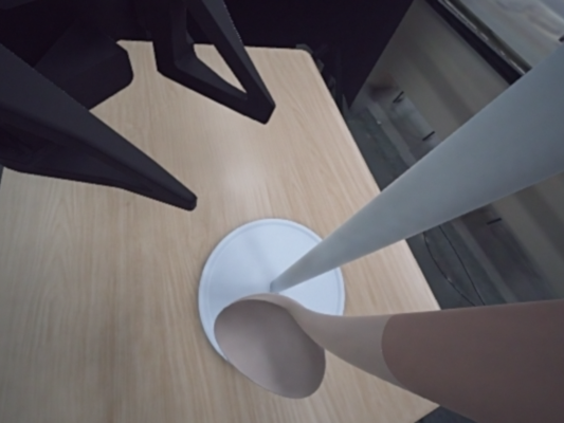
depth reading for the spot at (41, 40) (inches): 3.8
nearest pick (the spot at (475, 120), the spot at (284, 359)): spot at (475, 120)
the spot at (241, 367) camera distance (inches): 6.4
d(the spot at (203, 283), the spot at (284, 359)) (inches): 6.4
the spot at (203, 283) distance from viewpoint (inches): 11.4
range to the spot at (402, 319) (inches): 1.5
